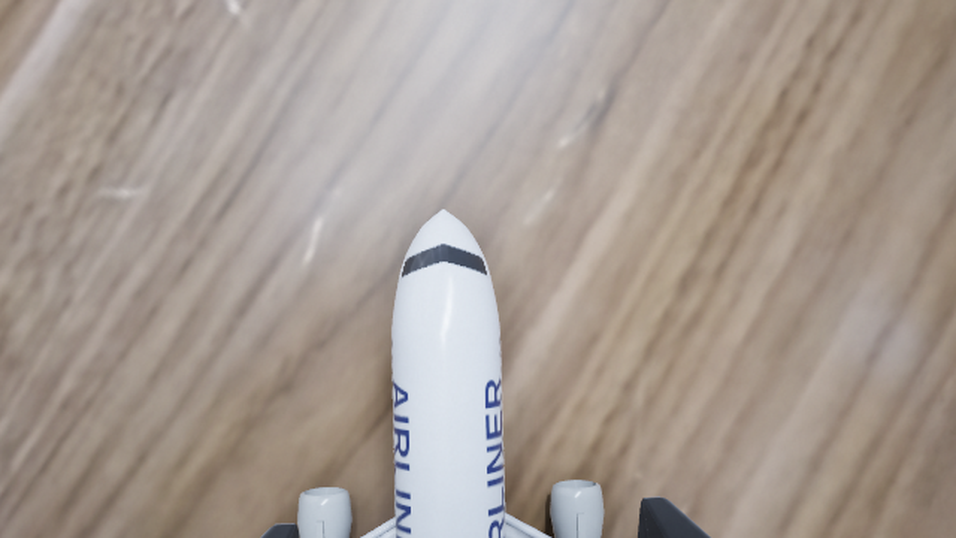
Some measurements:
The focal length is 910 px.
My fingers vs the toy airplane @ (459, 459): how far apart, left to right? Left 0.001 meters.
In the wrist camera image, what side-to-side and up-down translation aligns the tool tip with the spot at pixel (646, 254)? Right 0.034 meters, then up 0.008 meters.
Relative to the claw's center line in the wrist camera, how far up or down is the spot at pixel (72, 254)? Up 0.009 meters.
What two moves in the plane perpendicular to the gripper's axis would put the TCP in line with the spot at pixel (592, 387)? Right 0.024 meters, then down 0.013 meters.
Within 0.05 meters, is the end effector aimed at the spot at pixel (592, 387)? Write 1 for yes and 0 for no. 1
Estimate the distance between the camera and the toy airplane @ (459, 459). ~0.144 meters.
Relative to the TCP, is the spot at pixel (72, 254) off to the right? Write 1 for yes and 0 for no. 0
